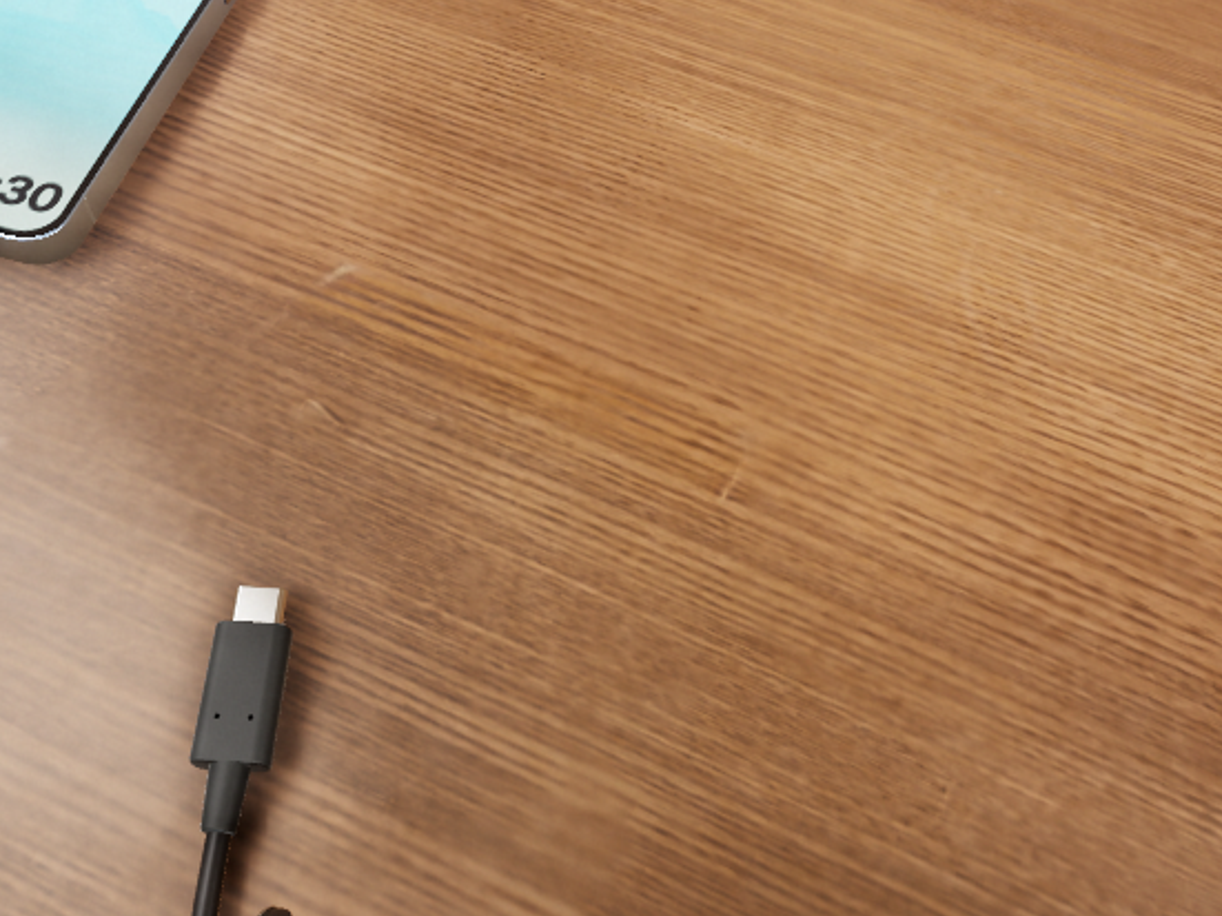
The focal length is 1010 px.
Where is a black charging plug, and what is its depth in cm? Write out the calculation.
Location: (251, 721)
Endpoints: (219, 831), (259, 587)
Size in the image = √((259 - 219)² + (831 - 587)²) = 247 px
Actual size ≈ 3.8 cm
Depth = focal length · actual size / size in the image = 1010 · 3.8 / 247 = 15.5 cm
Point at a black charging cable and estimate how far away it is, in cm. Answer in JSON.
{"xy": [209, 877], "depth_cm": 14.3}
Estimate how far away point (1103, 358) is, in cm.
20.4
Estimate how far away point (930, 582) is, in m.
0.177
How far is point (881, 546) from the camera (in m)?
0.180
